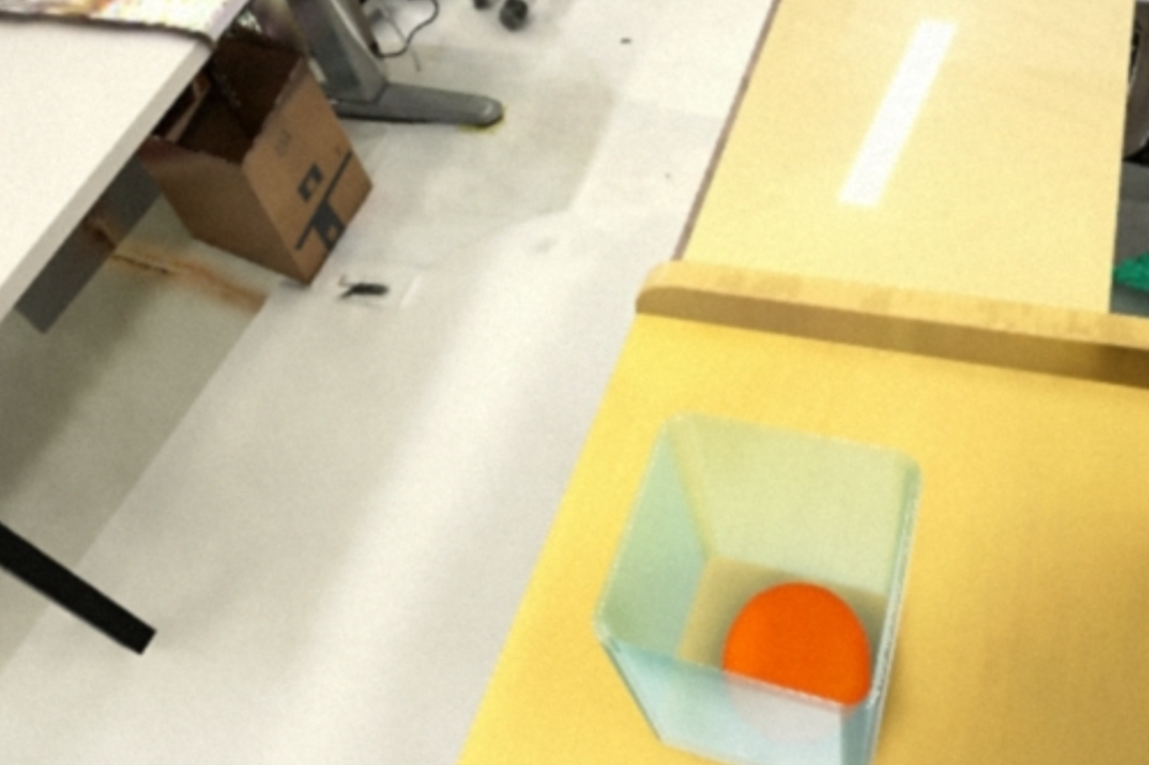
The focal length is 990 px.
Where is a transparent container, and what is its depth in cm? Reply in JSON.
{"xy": [673, 577], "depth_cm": 25.8}
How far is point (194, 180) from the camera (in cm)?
180.9
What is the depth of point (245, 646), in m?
1.453
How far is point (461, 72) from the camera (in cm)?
219.6
